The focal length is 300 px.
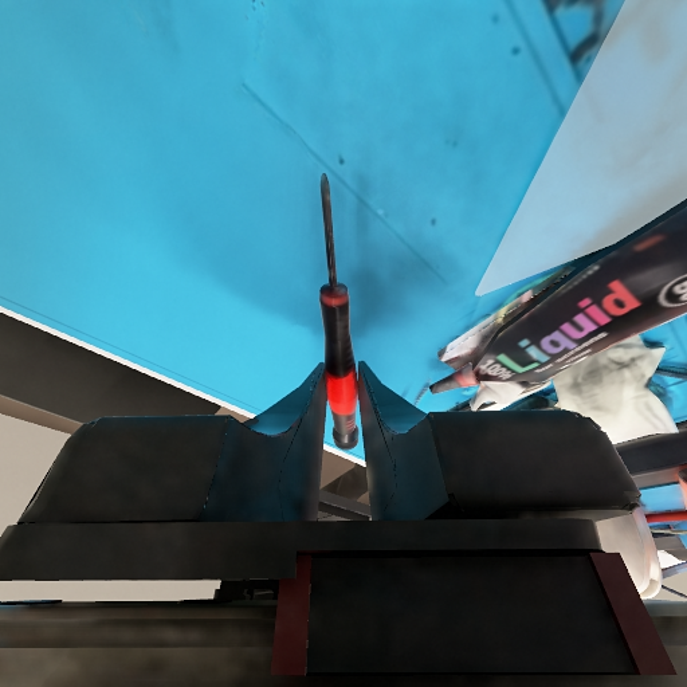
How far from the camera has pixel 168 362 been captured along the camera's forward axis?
7.51 inches

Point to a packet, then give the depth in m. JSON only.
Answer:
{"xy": [482, 332], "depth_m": 0.153}

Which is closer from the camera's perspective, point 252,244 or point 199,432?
point 199,432

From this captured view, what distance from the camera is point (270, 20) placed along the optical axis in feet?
0.27

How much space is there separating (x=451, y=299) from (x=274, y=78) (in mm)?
108

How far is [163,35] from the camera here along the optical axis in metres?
0.08

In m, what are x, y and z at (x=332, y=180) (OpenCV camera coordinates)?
(-0.004, -0.059, 0.109)

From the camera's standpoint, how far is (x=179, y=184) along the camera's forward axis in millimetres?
112

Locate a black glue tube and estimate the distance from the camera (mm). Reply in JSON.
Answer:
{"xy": [549, 342], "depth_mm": 136}

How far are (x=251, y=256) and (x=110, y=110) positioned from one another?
0.06 m

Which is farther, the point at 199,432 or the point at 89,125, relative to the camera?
the point at 89,125

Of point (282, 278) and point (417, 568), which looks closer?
point (417, 568)

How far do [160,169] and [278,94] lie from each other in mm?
51

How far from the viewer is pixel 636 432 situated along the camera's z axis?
0.20 metres

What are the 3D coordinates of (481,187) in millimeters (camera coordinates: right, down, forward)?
(50, -56, 108)

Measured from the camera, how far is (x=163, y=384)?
0.80 meters

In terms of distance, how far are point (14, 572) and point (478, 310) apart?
16.0 cm

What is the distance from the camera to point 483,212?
11.5 cm

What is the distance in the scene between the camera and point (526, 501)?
29mm
